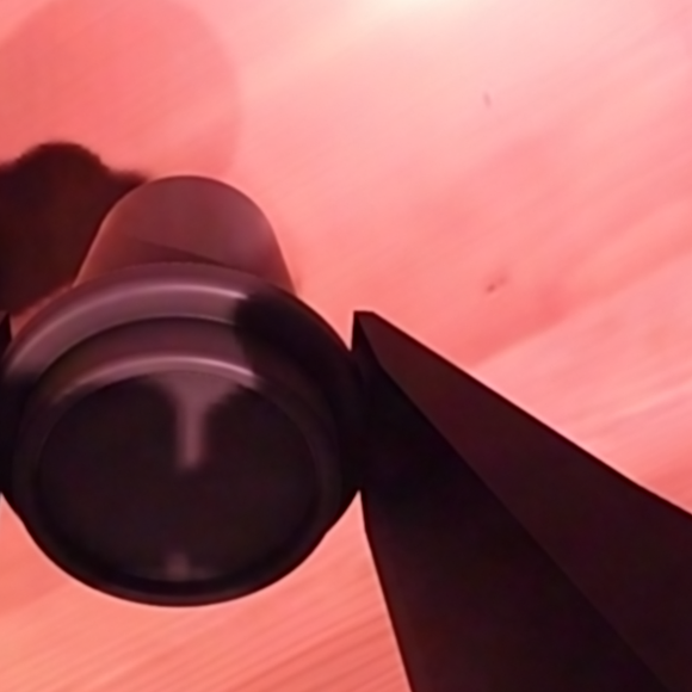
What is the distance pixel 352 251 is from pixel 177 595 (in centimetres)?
14.6

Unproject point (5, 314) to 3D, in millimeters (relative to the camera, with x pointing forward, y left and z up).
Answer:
(86, 34, 3)

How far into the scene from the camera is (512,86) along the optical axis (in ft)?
0.70

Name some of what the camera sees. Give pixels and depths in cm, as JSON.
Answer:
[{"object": "small dark container", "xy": [180, 462], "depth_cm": 7.9}]

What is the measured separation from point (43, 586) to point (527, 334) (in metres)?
0.15

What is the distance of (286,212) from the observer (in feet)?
0.71

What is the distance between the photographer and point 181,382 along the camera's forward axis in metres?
0.07

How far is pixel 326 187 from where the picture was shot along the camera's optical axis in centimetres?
21.6

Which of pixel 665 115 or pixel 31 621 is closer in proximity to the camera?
pixel 665 115

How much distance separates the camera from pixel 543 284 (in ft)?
0.77

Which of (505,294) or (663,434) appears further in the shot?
(663,434)

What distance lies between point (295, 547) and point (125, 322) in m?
0.03

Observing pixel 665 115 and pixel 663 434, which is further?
pixel 663 434

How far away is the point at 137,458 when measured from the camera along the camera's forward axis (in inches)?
3.10

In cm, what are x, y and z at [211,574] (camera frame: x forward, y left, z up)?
(8.7, 1.3, -2.1)

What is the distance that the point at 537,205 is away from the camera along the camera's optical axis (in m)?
0.23

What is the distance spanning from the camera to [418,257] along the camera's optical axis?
0.23 m

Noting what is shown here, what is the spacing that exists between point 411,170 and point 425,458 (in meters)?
0.16
